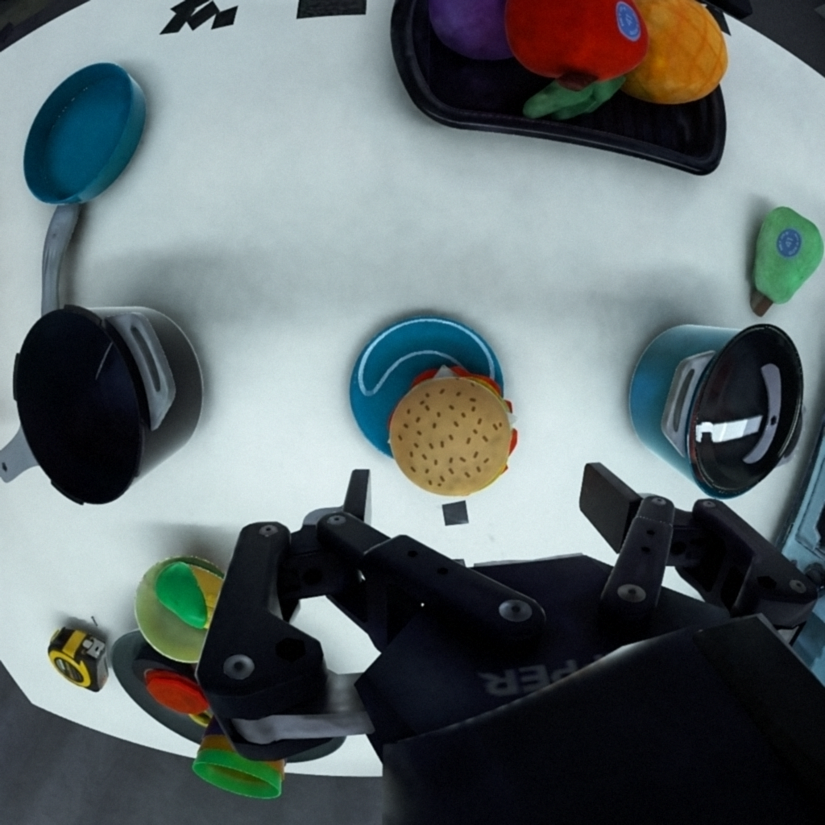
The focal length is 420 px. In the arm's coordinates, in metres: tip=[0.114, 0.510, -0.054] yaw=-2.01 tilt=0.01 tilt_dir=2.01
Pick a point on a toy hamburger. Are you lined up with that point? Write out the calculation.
Toy hamburger: at (457, 407)
Going straight down, the gripper lands at: (458, 444)
Gap right in the picture ≈ 0.000 m
Gap up in the picture ≈ 0.017 m
Picture right, in the arm's axes = (cos(yaw), sin(yaw)) = (cos(-2.01), sin(-2.01)) = (-0.425, -0.905)
Picture up, in the arm's axes = (-sin(yaw), cos(yaw)) = (0.905, -0.425)
Move = gap right · picture right + gap up · picture up = 0.000 · (-0.425, -0.905) + 0.017 · (0.905, -0.425) = (0.015, -0.007) m
Goal = tip + move = (0.114, 0.510) + (0.015, -0.007) = (0.129, 0.503) m
Length of the move = √(0.015² + (-0.007)²) = 0.017 m
Lined up (within 0.02 m)? 0.017 < 0.02, so yes
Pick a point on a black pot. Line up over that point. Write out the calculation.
Black pot: at (85, 399)
Going straight down, the gripper lands at: (458, 444)
Gap right in the picture ≈ -0.261 m
Gap up in the picture ≈ 0.015 m
Picture right, in the arm's axes = (cos(yaw), sin(yaw)) = (cos(-2.01), sin(-2.01)) = (-0.425, -0.905)
Picture up, in the arm's axes = (-sin(yaw), cos(yaw)) = (0.905, -0.425)
Move = gap right · picture right + gap up · picture up = -0.261 · (-0.425, -0.905) + 0.015 · (0.905, -0.425) = (0.124, 0.230) m
Goal = tip + move = (0.114, 0.510) + (0.124, 0.230) = (0.238, 0.740) m
Length of the move = √(0.124² + 0.230²) = 0.261 m
Lined up already (within 0.02 m)? 0.261 ≥ 0.02, so no
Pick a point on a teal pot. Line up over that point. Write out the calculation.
Teal pot: at (664, 362)
Going straight down, the gripper lands at: (458, 444)
Gap right in the picture ≈ 0.145 m
Gap up in the picture ≈ 0.040 m
Picture right, in the arm's axes = (cos(yaw), sin(yaw)) = (cos(-2.01), sin(-2.01)) = (-0.425, -0.905)
Picture up, in the arm's axes = (-sin(yaw), cos(yaw)) = (0.905, -0.425)
Move = gap right · picture right + gap up · picture up = 0.145 · (-0.425, -0.905) + 0.040 · (0.905, -0.425) = (-0.025, -0.148) m
Goal = tip + move = (0.114, 0.510) + (-0.025, -0.148) = (0.089, 0.362) m
Length of the move = √((-0.025)² + (-0.148)²) = 0.150 m
Lined up already (within 0.02 m)? 0.150 ≥ 0.02, so no
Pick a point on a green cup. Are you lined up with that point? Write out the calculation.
Green cup: at (252, 777)
Going straight down, the gripper lands at: (458, 444)
Gap right in the picture ≈ -0.170 m
Gap up in the picture ≈ -0.320 m
Picture right, in the arm's axes = (cos(yaw), sin(yaw)) = (cos(-2.01), sin(-2.01)) = (-0.425, -0.905)
Picture up, in the arm's axes = (-sin(yaw), cos(yaw)) = (0.905, -0.425)
Move = gap right · picture right + gap up · picture up = -0.170 · (-0.425, -0.905) + (-0.320) · (0.905, -0.425) = (-0.217, 0.290) m
Goal = tip + move = (0.114, 0.510) + (-0.217, 0.290) = (-0.103, 0.800) m
Length of the move = √((-0.217)² + 0.290²) = 0.362 m
Lined up (within 0.02 m)? 0.362 ≥ 0.02, so no
